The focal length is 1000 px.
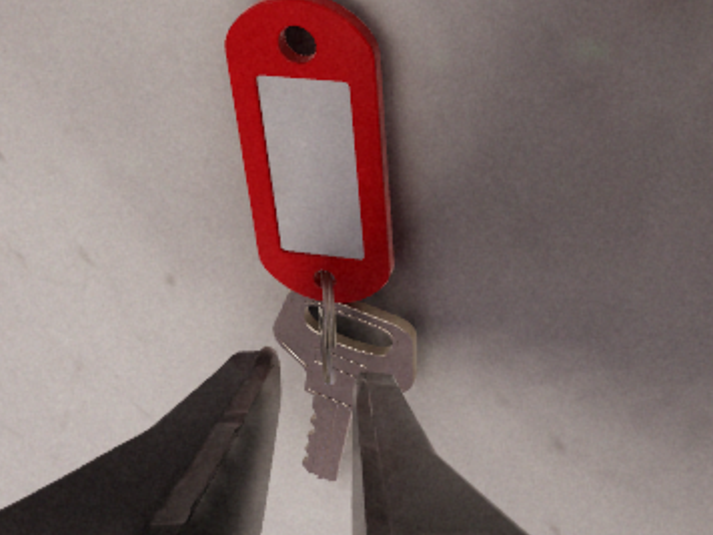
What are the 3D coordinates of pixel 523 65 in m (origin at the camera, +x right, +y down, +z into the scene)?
(0.021, -0.025, 0.123)

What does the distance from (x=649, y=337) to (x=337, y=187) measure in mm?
49

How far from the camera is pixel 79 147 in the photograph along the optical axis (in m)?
0.175

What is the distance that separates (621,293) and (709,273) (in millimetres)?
13

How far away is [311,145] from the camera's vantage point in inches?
5.57

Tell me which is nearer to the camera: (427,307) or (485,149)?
(485,149)

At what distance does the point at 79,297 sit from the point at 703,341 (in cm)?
12.4

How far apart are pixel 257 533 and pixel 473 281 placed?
4.7 centimetres

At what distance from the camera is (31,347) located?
22.4 cm

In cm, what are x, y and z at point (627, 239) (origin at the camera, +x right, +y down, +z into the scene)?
(3.6, -0.4, 13.0)

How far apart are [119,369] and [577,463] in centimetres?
10.0

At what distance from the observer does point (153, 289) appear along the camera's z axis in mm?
189

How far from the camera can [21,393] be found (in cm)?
23.8

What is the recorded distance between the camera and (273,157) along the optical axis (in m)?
0.145

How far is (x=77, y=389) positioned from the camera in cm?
22.4

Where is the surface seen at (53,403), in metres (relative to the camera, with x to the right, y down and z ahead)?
(-0.070, 0.031, 0.234)

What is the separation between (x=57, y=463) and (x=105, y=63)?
126 mm

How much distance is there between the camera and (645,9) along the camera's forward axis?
0.111 meters

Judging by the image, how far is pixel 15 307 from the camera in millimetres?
217
